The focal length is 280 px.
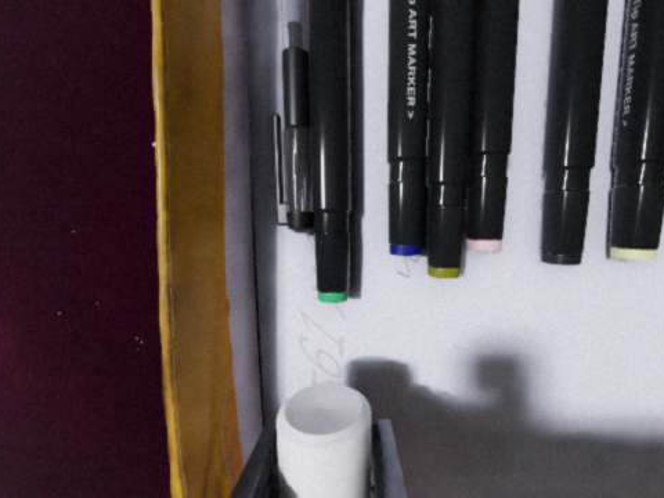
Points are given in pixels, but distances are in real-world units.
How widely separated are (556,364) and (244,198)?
148 millimetres

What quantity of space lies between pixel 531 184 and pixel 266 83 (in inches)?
4.49

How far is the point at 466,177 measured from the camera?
0.096 meters

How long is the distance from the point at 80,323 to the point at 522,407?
0.200 m

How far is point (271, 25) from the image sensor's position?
11.3 centimetres

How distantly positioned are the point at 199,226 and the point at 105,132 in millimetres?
75

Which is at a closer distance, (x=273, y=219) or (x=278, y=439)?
(x=278, y=439)

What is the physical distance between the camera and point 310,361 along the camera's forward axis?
4.95 inches

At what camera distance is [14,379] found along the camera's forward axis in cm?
14.7

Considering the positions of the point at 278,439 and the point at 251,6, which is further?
the point at 251,6

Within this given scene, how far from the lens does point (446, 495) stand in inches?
4.87

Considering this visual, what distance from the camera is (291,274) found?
0.403ft

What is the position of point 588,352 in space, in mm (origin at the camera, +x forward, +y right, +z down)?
(109, 109, 44)

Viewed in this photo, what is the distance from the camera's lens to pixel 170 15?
81 millimetres

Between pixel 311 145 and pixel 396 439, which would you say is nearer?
pixel 311 145

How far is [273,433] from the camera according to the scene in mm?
89

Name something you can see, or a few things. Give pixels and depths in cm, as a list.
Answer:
- black thick marker [577,104]: 8.7 cm

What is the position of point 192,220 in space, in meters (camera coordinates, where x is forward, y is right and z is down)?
(0.092, -0.042, -0.009)
